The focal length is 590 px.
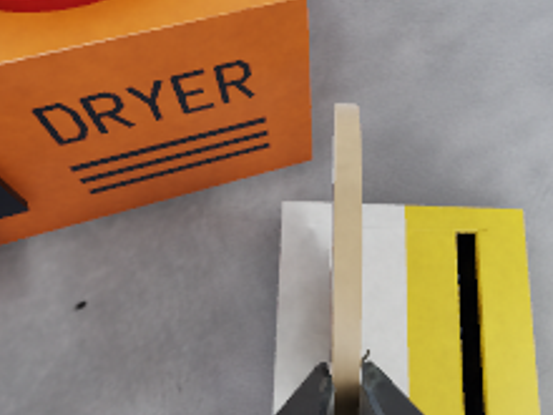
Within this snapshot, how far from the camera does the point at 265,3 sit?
20.3 centimetres

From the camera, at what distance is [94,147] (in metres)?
0.24

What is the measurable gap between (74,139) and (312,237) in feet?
0.32

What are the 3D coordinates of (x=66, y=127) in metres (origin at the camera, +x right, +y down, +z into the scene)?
(-0.072, -0.026, 0.231)

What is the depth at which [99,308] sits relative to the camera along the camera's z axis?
275 mm

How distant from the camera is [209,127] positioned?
253 millimetres

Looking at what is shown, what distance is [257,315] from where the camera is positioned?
267mm

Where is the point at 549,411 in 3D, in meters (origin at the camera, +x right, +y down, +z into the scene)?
(0.123, 0.091, 0.237)

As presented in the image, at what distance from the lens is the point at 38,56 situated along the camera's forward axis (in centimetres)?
19.9

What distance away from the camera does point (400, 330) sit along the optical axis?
8.85 inches

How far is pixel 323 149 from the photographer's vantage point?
30.2cm

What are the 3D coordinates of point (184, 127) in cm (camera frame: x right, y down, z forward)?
(-3.4, -3.0, 24.8)

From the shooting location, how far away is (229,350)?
26.2 cm
